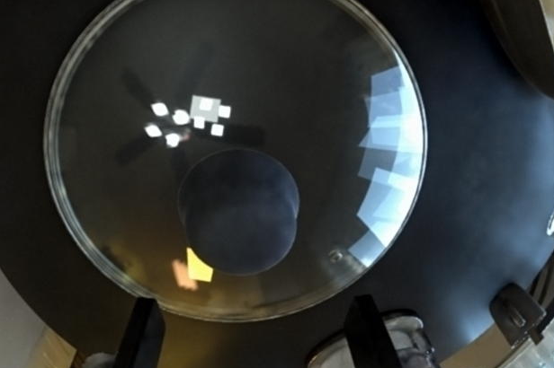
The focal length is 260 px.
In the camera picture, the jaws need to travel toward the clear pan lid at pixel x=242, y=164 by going up.
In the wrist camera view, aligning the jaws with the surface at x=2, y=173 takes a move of 8 in to the left and 1 in up.
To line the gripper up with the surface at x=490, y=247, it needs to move 12 in to the right.
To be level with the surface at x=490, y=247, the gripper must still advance 4 in.
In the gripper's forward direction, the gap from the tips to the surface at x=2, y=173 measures 3 in.
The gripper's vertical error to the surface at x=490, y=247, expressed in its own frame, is 4 in down.
